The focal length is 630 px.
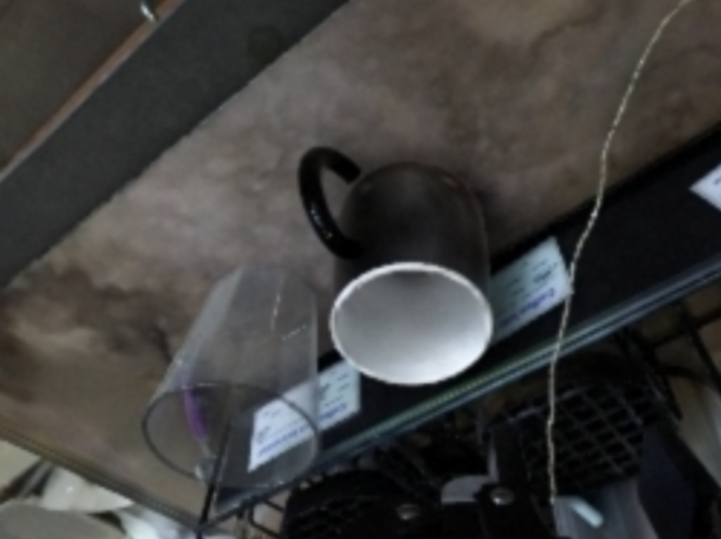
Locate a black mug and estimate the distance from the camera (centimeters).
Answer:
(408, 249), 30.0 centimeters

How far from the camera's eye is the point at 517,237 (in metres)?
0.395

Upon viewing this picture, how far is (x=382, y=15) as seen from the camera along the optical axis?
326 mm

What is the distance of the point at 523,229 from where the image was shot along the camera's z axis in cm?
39.1

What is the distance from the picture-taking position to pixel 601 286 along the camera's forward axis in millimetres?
319

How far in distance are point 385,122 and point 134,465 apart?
1.258ft

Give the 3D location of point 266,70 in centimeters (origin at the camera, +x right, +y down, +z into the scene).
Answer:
(-4.3, -9.6, 34.7)

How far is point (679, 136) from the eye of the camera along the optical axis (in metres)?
0.348

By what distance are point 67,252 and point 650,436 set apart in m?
0.375

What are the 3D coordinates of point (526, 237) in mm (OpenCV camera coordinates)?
(105, -18, 390)

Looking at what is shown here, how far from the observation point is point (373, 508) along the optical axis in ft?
0.377

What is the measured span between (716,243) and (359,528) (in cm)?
25.2

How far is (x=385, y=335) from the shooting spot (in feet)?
1.195

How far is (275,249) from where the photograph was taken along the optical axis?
16.25 inches

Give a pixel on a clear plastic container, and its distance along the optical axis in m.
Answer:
(203, 430), 0.389 m
